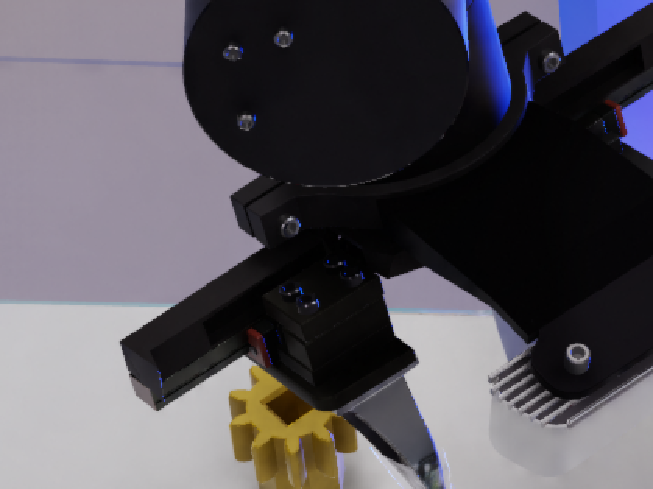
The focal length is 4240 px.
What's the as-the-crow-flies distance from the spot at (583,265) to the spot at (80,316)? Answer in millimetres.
About 254 millimeters.
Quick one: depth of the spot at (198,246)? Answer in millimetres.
Looks like 2168 millimeters.
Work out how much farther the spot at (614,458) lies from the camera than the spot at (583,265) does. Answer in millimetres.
Estimated 172 millimeters.
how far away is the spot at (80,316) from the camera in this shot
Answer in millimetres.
Estimated at 1179 millimeters.
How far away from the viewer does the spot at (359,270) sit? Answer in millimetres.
Estimated at 994 millimeters.
